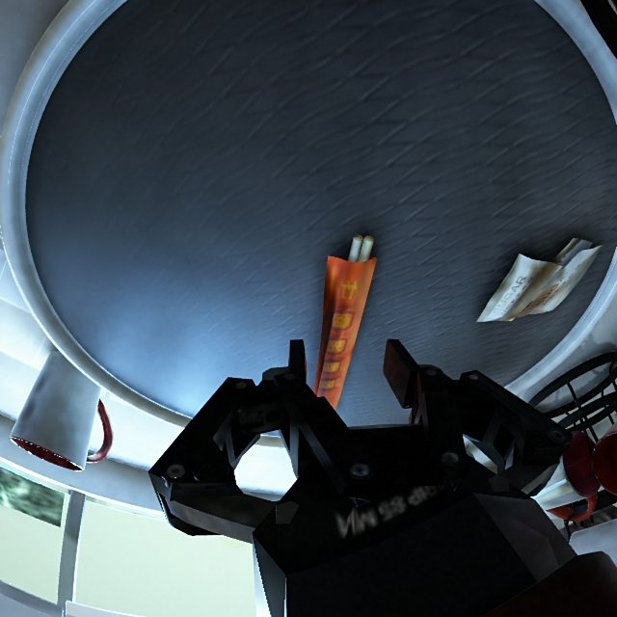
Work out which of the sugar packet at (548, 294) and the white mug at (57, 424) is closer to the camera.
the sugar packet

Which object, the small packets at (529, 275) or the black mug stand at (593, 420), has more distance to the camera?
the black mug stand

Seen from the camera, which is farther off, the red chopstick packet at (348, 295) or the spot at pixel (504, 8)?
the red chopstick packet at (348, 295)

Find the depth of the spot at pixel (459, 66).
3.4 inches

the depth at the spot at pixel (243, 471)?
23.4 inches

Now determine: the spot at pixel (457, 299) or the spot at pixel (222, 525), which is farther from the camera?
the spot at pixel (457, 299)

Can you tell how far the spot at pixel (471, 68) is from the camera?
3.4 inches

